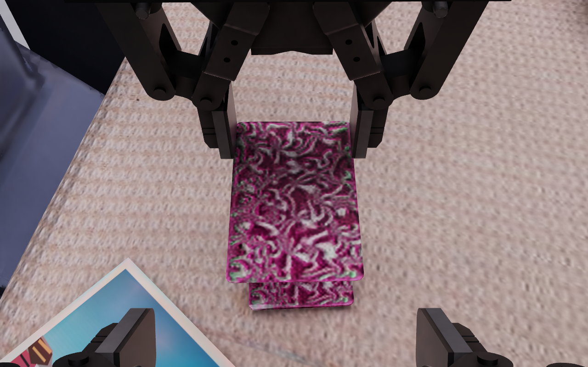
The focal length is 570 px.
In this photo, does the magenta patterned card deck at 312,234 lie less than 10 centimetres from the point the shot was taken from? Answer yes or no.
no
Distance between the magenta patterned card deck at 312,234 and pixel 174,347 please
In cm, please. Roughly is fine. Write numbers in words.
eleven centimetres
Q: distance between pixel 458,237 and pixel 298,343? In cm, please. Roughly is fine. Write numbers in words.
eleven centimetres
